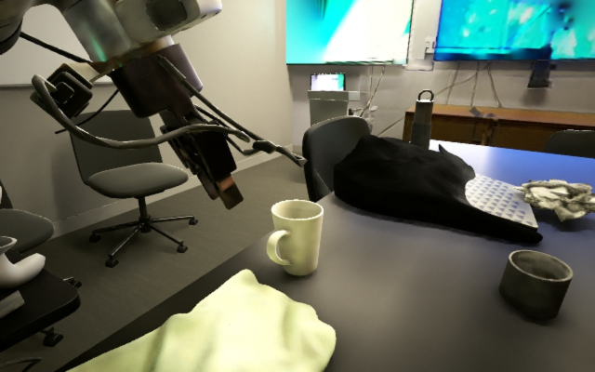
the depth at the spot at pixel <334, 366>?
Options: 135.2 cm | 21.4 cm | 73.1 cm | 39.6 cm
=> 39.6 cm
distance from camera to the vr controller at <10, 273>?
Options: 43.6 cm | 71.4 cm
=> 43.6 cm
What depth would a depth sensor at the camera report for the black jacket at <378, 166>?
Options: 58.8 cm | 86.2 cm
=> 86.2 cm
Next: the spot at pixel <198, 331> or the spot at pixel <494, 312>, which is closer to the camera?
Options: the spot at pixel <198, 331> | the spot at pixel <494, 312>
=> the spot at pixel <198, 331>
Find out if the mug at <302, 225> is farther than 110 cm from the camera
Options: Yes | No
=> No
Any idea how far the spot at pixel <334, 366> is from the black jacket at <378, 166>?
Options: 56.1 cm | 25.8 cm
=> 56.1 cm
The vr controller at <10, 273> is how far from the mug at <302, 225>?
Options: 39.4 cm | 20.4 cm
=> 39.4 cm
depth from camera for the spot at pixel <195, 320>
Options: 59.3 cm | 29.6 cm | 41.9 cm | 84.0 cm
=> 41.9 cm
